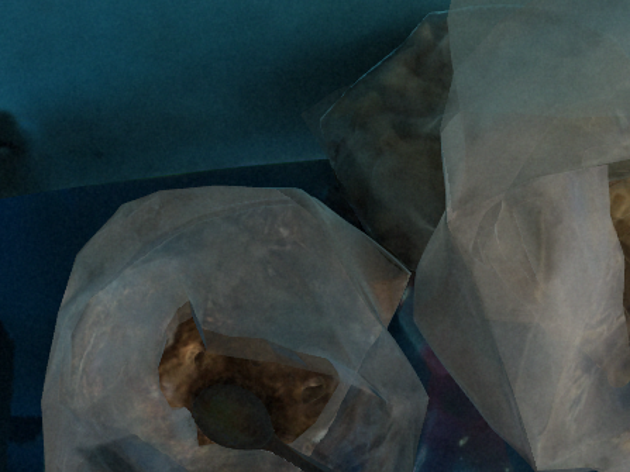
Let me know the depth of the spot at pixel 3,55. Use m. Leave out the unit.

0.278

camera to the spot at pixel 189,119 distance pls
Use m. Leave out the unit.

0.355

From where this photo was taken, how far away is the spot at pixel 375,202? Use m. Leave out the unit.

0.265

Identify the one closer to the camera: the spot at pixel 307,378 or the spot at pixel 315,38.

spot at pixel 307,378

